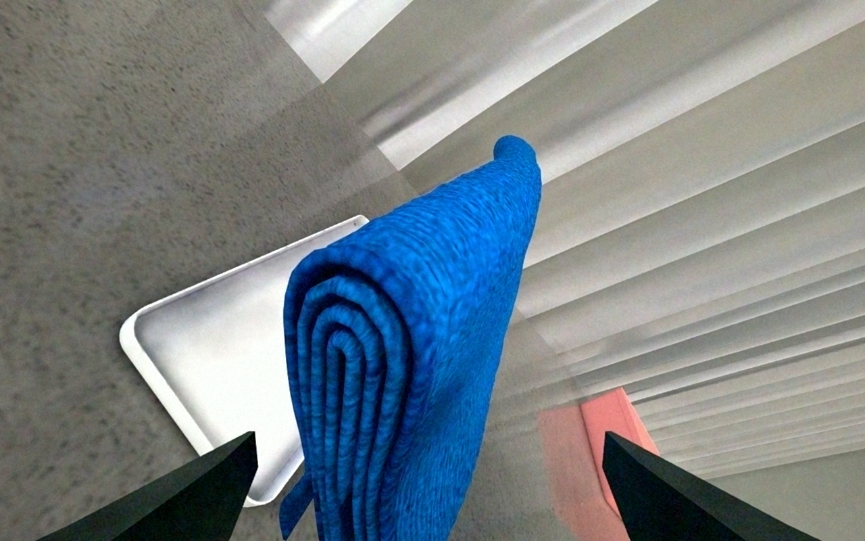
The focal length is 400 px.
sideways move to the surface at (136,483) (mm): 112 left
the surface at (209,85) left or right of hand: left
viewer distance to the surface at (209,85) (mm): 282
the surface at (25,397) separation from fingertips (mm): 142
gripper approach offset of the surface at (136,483) (mm): 45
